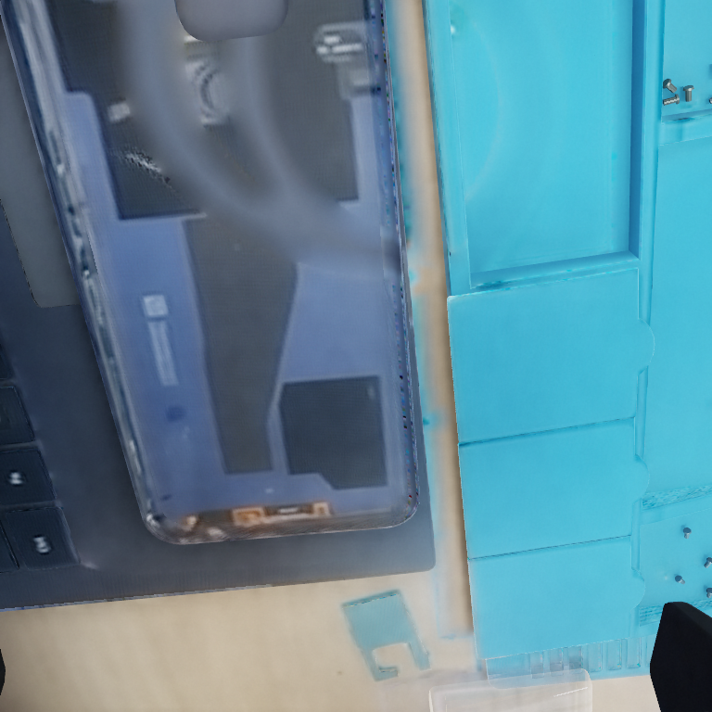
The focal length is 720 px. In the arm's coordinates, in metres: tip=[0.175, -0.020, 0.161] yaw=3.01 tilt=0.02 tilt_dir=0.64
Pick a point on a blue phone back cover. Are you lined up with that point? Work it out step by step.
Blue phone back cover: pixel (292, 248)
Going straight down, the gripper lands at: (340, 374)
Offset right in the image ~ -0.011 m
Offset up in the image ~ 0.033 m
Image right, in the arm's axes = (cos(yaw), sin(yaw)) = (cos(3.01), sin(3.01)) = (-0.991, 0.131)
Image up, in the arm's axes = (-sin(yaw), cos(yaw)) = (-0.131, -0.991)
Move = offset right * image right + offset up * image up = -0.011 * (-0.991, 0.131) + 0.033 * (-0.131, -0.991) = (0.007, -0.034) m
Target = tip + move = (0.175, -0.020) + (0.007, -0.034) = (0.182, -0.054) m
Length of the move = sqrt(0.007**2 + (-0.034)**2) = 0.035 m
Lined up (within 0.02 m)? 0.035 >= 0.02, so no
